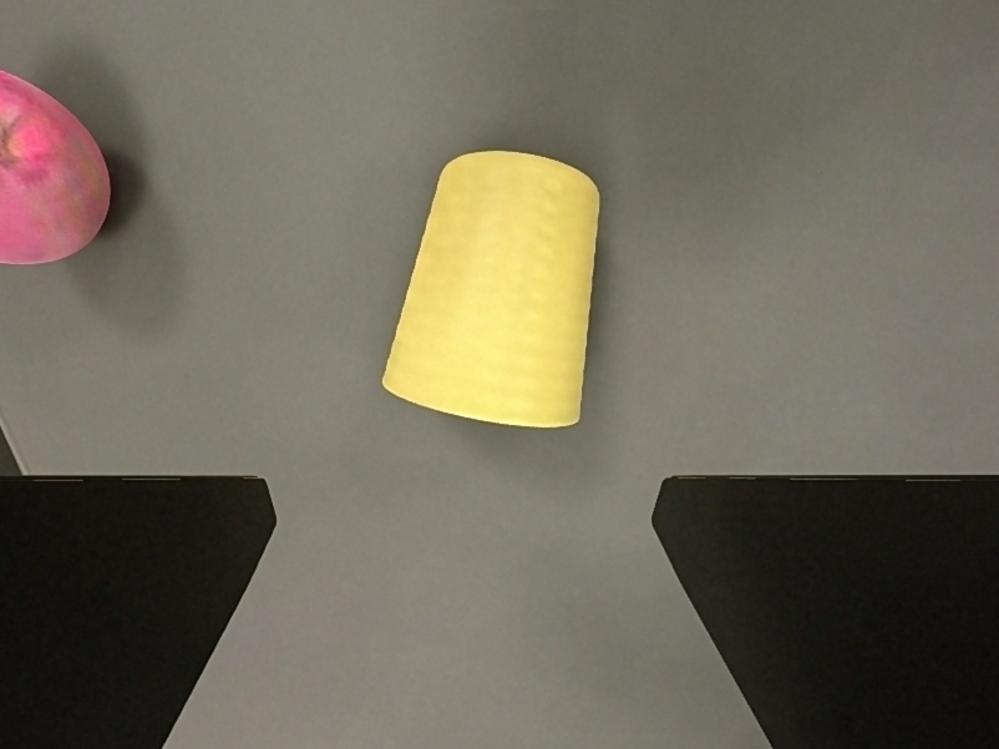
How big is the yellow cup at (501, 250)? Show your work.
Actual size ≈ 8.2 cm
Opposite edges: (478, 419), (516, 152)
Apparent size = √((516 - 478)² + (419 - 152)²) = 270 px
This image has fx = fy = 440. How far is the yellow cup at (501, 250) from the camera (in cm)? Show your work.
Depth = focal length × actual size / apparent size = 440 × 8.2 / 270 = 13.4 cm
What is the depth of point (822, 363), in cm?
17.8
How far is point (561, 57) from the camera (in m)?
0.172
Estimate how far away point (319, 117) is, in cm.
19.7
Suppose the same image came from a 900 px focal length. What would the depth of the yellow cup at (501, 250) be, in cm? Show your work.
Depth = focal length × actual size / apparent size = 900 × 8.2 / 270 = 27.3 cm
